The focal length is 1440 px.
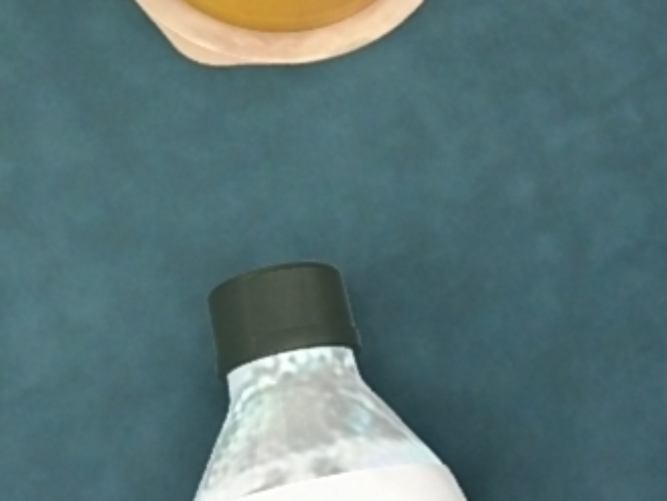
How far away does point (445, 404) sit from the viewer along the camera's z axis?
33.4cm

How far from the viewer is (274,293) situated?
0.954ft

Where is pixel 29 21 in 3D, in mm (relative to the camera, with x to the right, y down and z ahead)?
(-75, -56, 356)

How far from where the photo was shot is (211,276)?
1.115ft

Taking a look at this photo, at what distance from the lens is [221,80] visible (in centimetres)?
35.5

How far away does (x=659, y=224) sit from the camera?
1.152 ft

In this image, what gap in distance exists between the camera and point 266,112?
0.353m

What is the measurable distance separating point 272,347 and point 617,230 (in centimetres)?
10.5

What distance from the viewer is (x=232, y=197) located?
1.135 feet

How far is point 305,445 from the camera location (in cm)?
27.4

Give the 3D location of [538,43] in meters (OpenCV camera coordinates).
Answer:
(0.051, -0.052, 0.363)

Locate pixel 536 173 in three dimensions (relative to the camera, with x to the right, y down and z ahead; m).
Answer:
(0.050, -0.019, 0.353)

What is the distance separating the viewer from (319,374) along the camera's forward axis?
0.288m
